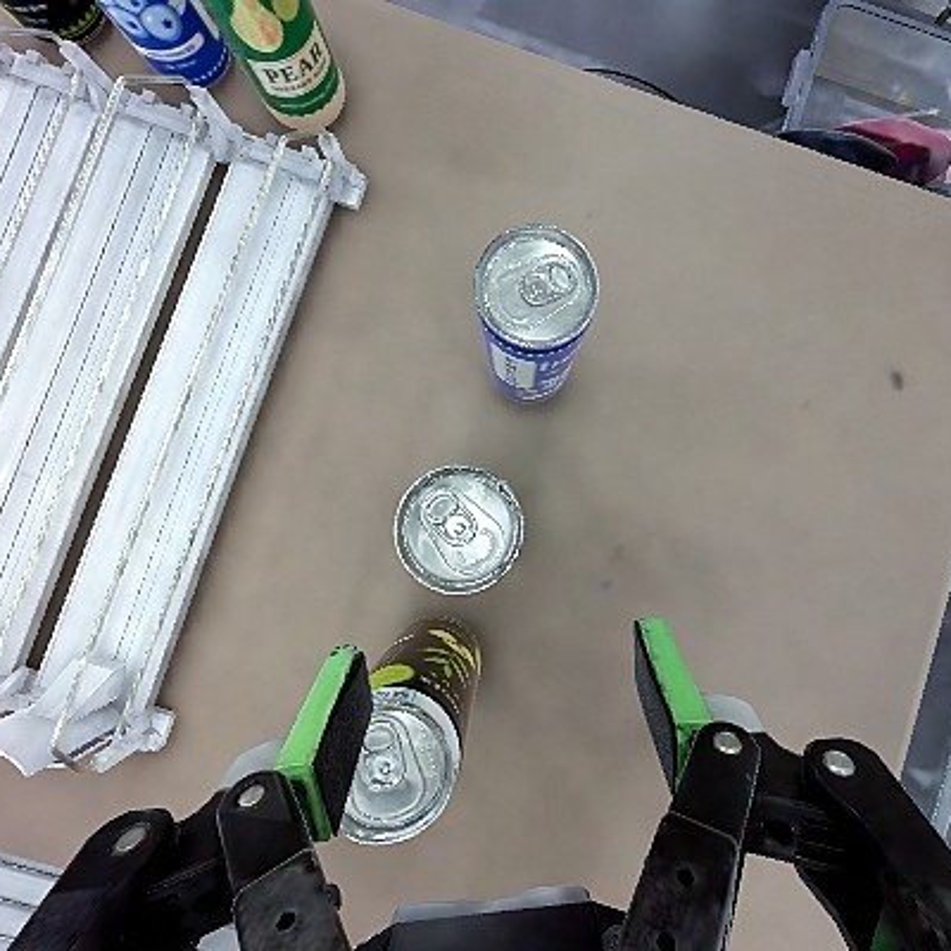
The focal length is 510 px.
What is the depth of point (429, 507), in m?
0.204
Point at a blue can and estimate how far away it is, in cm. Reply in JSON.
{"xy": [550, 322], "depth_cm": 21.0}
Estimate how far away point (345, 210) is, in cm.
33.5
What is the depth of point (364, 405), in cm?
33.1
